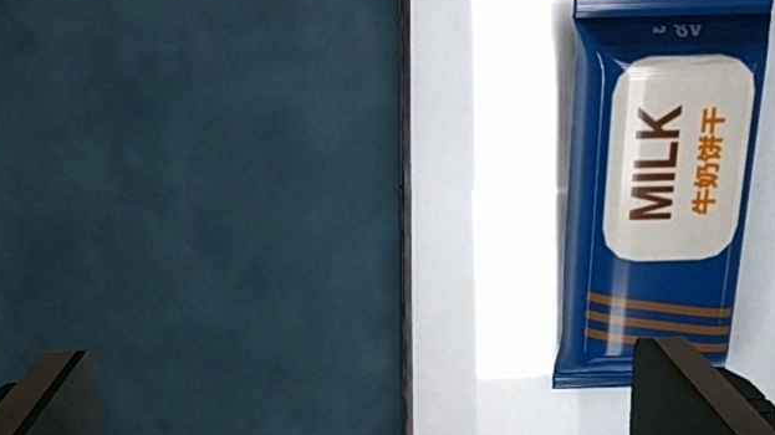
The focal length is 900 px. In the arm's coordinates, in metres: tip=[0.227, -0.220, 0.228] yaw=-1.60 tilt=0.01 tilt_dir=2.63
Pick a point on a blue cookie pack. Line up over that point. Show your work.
Blue cookie pack: pixel (689, 189)
Going straight down, the gripper lands at: (360, 193)
Offset right in the image ≈ 0.093 m
Offset up in the image ≈ 0.006 m
Image right, in the arm's axes = (cos(yaw), sin(yaw)) = (cos(-1.60), sin(-1.60)) = (-0.029, -1.000)
Image up, in the arm's axes = (-sin(yaw), cos(yaw)) = (1.000, -0.029)
Move = offset right × image right + offset up × image up = 0.093 × (-0.029, -1.000) + 0.006 × (1.000, -0.029) = (0.003, -0.093) m
Target = tip + move = (0.227, -0.220) + (0.003, -0.093) = (0.230, -0.313) m
Length of the move = √(0.003² + (-0.093)²) = 0.093 m
Already lined up (within 0.02 m)? 0.093 ≥ 0.02, so no
